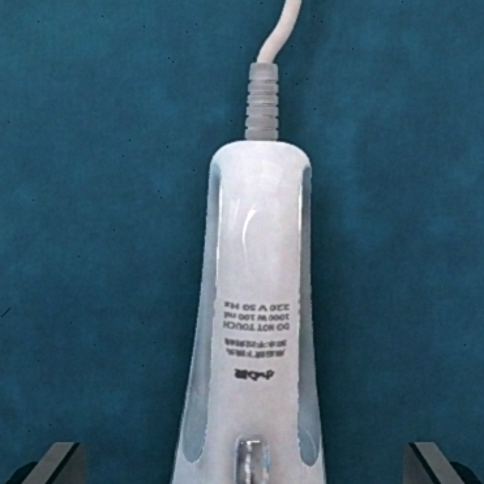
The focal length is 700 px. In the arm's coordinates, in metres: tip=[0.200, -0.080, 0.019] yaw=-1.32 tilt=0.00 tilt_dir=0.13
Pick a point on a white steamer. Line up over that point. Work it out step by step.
White steamer: pixel (249, 476)
Where the gripper would land: (246, 414)
Gap right in the image: about 0.000 m
Gap up in the image: about -0.019 m
Image right, in the arm's axes = (cos(yaw), sin(yaw)) = (cos(-1.32), sin(-1.32)) = (0.248, -0.969)
Image up, in the arm's axes = (-sin(yaw), cos(yaw)) = (0.969, 0.248)
Move = gap right * image right + gap up * image up = 0.000 * (0.248, -0.969) + (-0.019) * (0.969, 0.248) = (-0.018, -0.005) m
Target = tip + move = (0.200, -0.080) + (-0.018, -0.005) = (0.182, -0.085) m
Length of the move = sqrt((-0.018)^2 + (-0.005)^2) = 0.019 m
Lined up before the move (within 0.02 m)? 0.019 < 0.02, so yes
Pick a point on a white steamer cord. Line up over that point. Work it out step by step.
White steamer cord: pixel (287, 15)
Where the gripper would land: (246, 414)
Gap right in the image: about 0.015 m
Gap up in the image: about 0.141 m
Image right, in the arm's axes = (cos(yaw), sin(yaw)) = (cos(-1.32), sin(-1.32)) = (0.248, -0.969)
Image up, in the arm's axes = (-sin(yaw), cos(yaw)) = (0.969, 0.248)
Move = gap right * image right + gap up * image up = 0.015 * (0.248, -0.969) + 0.141 * (0.969, 0.248) = (0.140, 0.020) m
Target = tip + move = (0.200, -0.080) + (0.140, 0.020) = (0.340, -0.060) m
Length of the move = sqrt(0.140^2 + 0.020^2) = 0.141 m
Lined up before the move (within 0.02 m)? 0.141 >= 0.02, so no
